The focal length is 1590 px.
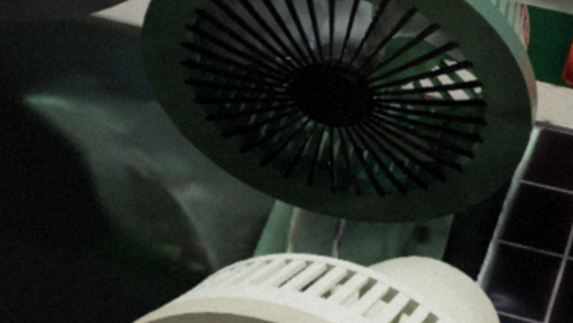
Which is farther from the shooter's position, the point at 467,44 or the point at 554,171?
the point at 554,171

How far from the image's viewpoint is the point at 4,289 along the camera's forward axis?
0.935 metres

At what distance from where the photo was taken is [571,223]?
0.963 meters

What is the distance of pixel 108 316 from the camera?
3.017 ft

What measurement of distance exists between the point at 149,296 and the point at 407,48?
0.864 ft

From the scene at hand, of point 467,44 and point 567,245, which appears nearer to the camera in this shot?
point 467,44

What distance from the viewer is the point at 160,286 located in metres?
0.939

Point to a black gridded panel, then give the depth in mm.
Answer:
(572, 312), 903 mm

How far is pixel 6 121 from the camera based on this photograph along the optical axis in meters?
1.059

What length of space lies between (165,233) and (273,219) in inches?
2.62

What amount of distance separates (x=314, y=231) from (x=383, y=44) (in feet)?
0.662

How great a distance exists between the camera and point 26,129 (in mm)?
1053

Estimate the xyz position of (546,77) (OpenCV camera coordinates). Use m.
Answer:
(0.185, -0.059, 1.126)

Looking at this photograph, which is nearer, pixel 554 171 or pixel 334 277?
pixel 334 277

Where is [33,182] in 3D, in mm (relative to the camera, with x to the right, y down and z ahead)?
(-160, 14, 1011)

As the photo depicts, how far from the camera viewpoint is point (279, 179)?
2.816 ft

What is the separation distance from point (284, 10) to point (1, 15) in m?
0.429

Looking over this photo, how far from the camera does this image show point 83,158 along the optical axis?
1030 mm
